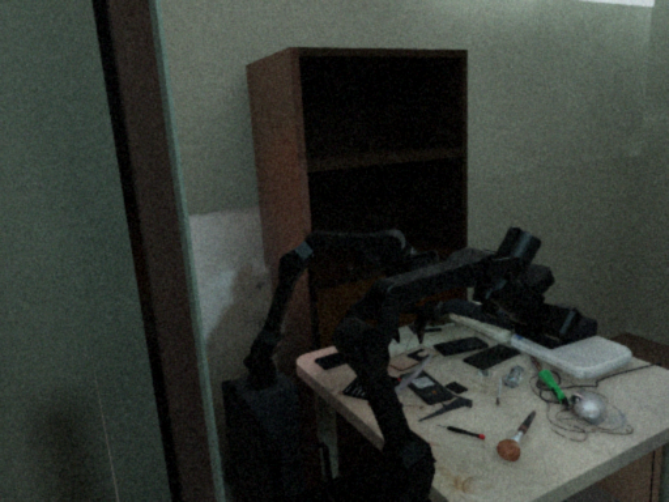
the black phone @ (480, 361) distance from lens (m) = 1.43
nearer of the silver computer mouse @ (593, 409) and the white slab @ (593, 362) = silver computer mouse
greater camera distance (the brown soft brush @ (510, 447), the point at (578, 183)) = point at (578, 183)
straight-line distance the white slab @ (593, 362) to the black phone @ (480, 361) (m) = 0.29
distance from camera to the point at (359, 480) (m) = 1.39
the point at (571, 264) camera range (m) = 2.85
Euclidean distance the brown soft brush @ (510, 447) to the silver computer mouse @ (593, 409) (m) = 0.25
the point at (474, 192) z distance from camera (m) = 2.41
